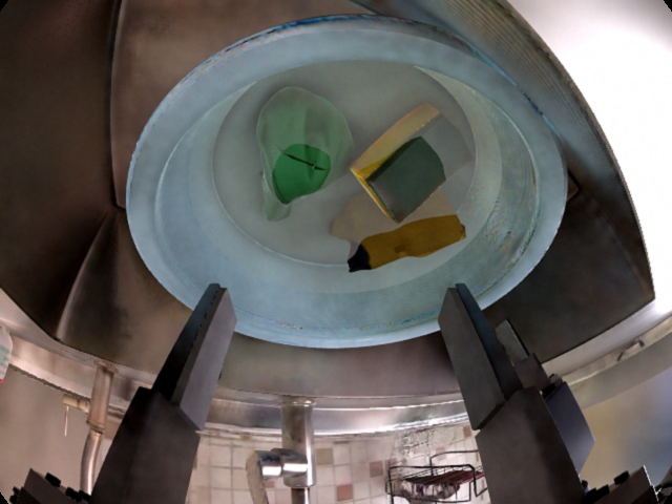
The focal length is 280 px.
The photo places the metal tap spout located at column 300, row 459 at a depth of 0.272 m.
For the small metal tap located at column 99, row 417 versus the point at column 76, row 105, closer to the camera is the point at column 76, row 105.
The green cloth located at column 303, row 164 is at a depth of 0.211 m.
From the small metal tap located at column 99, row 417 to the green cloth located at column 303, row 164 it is 0.337 m.
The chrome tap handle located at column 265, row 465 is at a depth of 0.240 m.
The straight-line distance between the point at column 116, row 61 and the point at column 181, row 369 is 0.288 m.
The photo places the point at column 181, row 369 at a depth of 0.065 m.
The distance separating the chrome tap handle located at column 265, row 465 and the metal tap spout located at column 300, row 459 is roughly 0.050 m.
